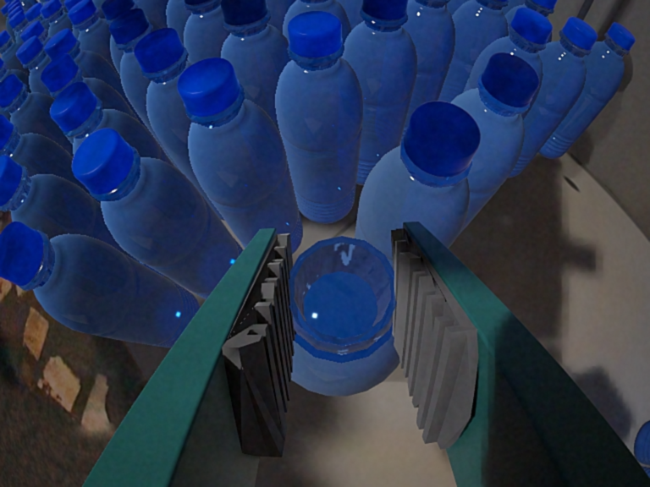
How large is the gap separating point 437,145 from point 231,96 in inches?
3.61

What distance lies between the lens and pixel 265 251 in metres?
0.063

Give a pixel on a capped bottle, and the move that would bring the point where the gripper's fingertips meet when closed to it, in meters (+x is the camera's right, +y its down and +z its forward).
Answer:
(90,277), offset (-0.125, 0.010, 0.059)

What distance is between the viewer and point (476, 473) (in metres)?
0.030

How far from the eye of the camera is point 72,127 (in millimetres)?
138

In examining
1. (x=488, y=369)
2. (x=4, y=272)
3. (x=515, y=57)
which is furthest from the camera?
(x=515, y=57)

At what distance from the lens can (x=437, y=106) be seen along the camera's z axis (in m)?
0.113

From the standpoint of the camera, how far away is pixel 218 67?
128 mm

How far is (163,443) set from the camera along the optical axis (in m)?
0.022

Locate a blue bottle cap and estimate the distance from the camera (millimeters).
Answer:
(522, 84), 121 millimeters

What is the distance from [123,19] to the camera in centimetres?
15.9

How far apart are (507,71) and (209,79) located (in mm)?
137

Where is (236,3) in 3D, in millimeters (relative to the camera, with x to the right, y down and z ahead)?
(-52, -141, 151)

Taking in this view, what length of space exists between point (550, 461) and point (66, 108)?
0.698ft

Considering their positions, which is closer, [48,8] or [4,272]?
[4,272]

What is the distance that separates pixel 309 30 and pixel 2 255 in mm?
181

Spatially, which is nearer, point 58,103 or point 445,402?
point 445,402

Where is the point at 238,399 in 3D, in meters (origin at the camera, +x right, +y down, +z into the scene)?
(-0.010, 0.019, 0.035)

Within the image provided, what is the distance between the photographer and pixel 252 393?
37 mm
